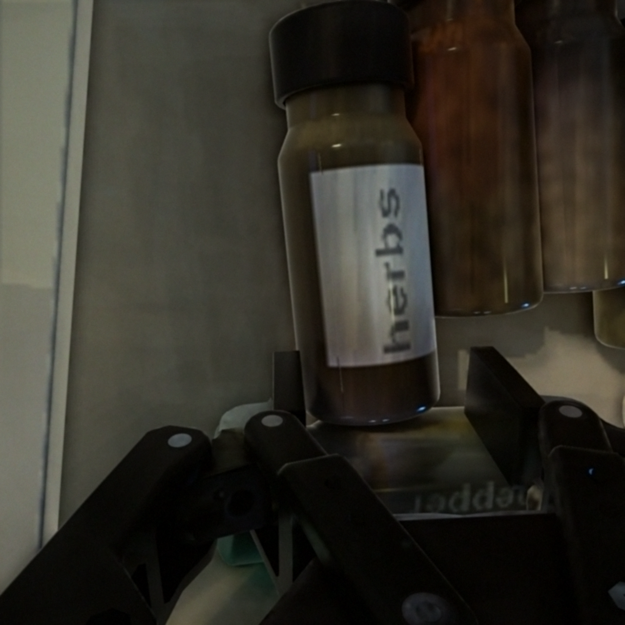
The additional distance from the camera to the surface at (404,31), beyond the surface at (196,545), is 41 mm.
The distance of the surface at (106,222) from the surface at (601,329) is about 175 mm.
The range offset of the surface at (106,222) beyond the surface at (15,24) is 76 mm.
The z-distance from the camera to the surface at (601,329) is 220 mm.
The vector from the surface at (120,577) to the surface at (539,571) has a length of 59 mm.
